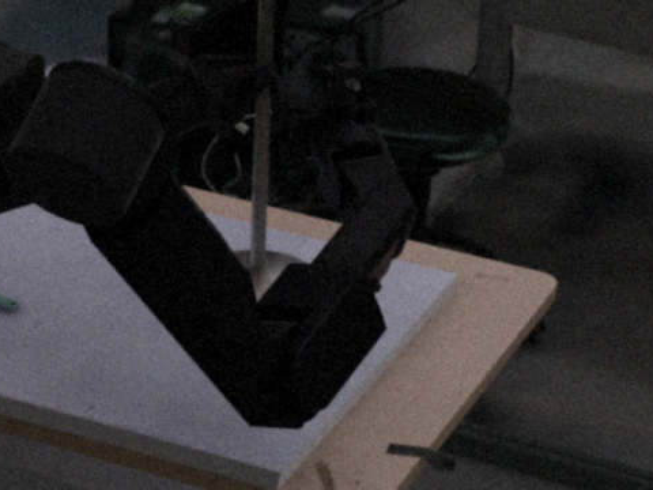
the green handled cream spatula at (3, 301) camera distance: 309 centimetres
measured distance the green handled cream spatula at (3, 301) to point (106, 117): 73 centimetres
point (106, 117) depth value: 240 centimetres
